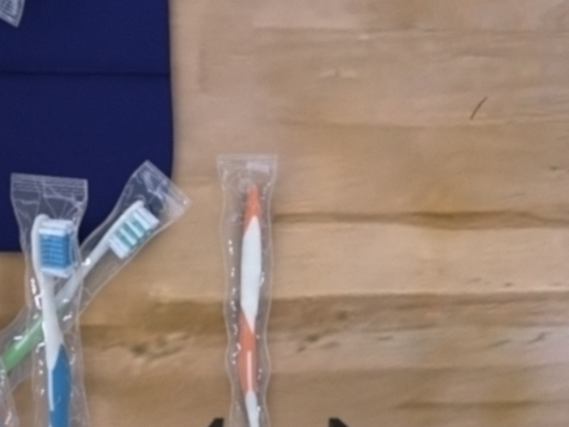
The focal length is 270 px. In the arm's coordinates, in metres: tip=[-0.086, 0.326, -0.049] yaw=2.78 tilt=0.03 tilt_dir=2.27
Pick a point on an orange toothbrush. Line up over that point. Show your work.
Orange toothbrush: at (246, 286)
Spot straight below the gripper: (265, 344)
Offset right in the picture ≈ -0.010 m
Offset up in the picture ≈ 0.035 m
Picture right, in the arm's axes = (cos(yaw), sin(yaw)) = (cos(2.78), sin(2.78)) = (-0.935, 0.354)
Picture up, in the arm's axes = (-sin(yaw), cos(yaw)) = (-0.354, -0.935)
Move = offset right × picture right + offset up × picture up = -0.010 × (-0.935, 0.354) + 0.035 × (-0.354, -0.935) = (-0.003, -0.036) m
Goal = tip + move = (-0.086, 0.326) + (-0.003, -0.036) = (-0.089, 0.290) m
Length of the move = √((-0.003)² + (-0.036)²) = 0.036 m
Already lined up (within 0.02 m)? 0.036 ≥ 0.02, so no
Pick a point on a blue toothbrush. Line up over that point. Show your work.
Blue toothbrush: at (48, 239)
Spot straight below the gripper: (265, 344)
Offset right in the picture ≈ -0.092 m
Offset up in the picture ≈ 0.063 m
Picture right, in the arm's axes = (cos(yaw), sin(yaw)) = (cos(2.78), sin(2.78)) = (-0.935, 0.354)
Picture up, in the arm's axes = (-sin(yaw), cos(yaw)) = (-0.354, -0.935)
Move = offset right × picture right + offset up × picture up = -0.092 × (-0.935, 0.354) + 0.063 × (-0.354, -0.935) = (0.064, -0.091) m
Goal = tip + move = (-0.086, 0.326) + (0.064, -0.091) = (-0.022, 0.235) m
Length of the move = √(0.064² + (-0.091)²) = 0.111 m
Already lined up (within 0.02 m)? 0.111 ≥ 0.02, so no
